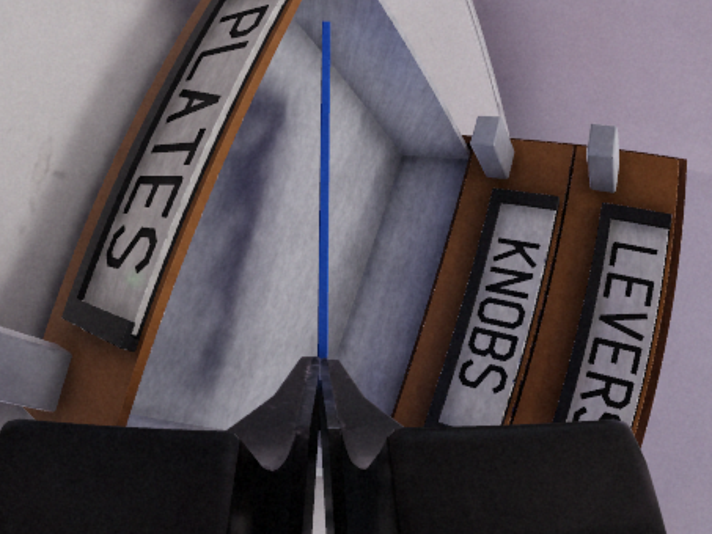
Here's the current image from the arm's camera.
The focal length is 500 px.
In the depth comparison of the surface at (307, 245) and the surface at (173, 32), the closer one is the surface at (173, 32).
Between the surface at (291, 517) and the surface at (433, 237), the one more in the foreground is the surface at (291, 517).
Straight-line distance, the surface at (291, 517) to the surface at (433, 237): 0.235m.
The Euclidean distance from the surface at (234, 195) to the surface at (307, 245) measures 0.058m.
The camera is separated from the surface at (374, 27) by 0.212m.
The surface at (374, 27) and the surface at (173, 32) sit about 0.090m from each other.
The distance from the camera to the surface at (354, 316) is 0.299m.
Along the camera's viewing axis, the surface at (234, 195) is 0.209m out.
